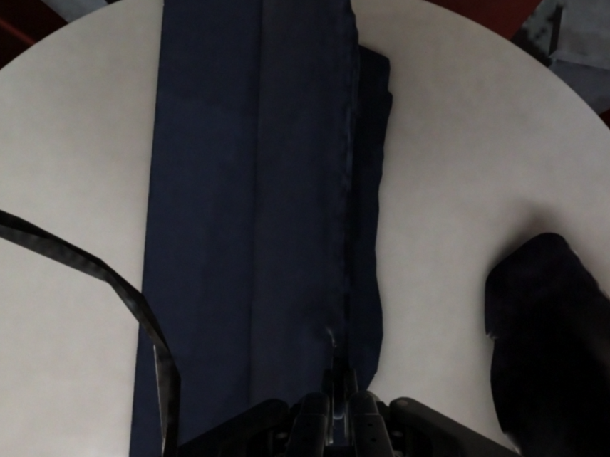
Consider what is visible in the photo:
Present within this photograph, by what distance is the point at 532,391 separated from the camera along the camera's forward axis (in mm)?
207

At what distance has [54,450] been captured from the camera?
1.005ft

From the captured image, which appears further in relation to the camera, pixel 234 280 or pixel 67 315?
pixel 67 315

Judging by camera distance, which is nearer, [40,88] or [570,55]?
[570,55]

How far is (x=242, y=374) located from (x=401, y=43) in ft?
1.149

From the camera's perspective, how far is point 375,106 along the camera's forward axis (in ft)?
0.930

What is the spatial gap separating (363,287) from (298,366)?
3.68 inches

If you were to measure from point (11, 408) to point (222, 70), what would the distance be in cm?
36.3

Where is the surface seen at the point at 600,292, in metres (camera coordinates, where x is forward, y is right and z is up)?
(0.221, 0.243, -0.052)

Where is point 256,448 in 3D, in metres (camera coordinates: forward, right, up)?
(0.144, -0.019, -0.098)

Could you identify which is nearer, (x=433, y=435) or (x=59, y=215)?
(x=433, y=435)

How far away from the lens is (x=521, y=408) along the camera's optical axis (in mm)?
220

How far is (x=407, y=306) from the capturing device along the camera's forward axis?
0.275 m

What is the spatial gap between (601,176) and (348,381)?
313mm

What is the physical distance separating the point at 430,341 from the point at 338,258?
15.4 centimetres

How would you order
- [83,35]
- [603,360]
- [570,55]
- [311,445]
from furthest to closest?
[83,35] > [570,55] > [603,360] > [311,445]

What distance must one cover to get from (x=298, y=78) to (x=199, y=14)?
0.506 feet

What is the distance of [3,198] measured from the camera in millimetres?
329

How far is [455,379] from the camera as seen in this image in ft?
0.874

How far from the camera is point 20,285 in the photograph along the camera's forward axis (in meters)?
0.321

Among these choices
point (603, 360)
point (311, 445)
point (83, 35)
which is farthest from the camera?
point (83, 35)

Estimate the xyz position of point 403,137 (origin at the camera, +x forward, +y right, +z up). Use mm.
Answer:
(285, 101, 92)

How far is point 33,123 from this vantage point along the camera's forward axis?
33.0 centimetres
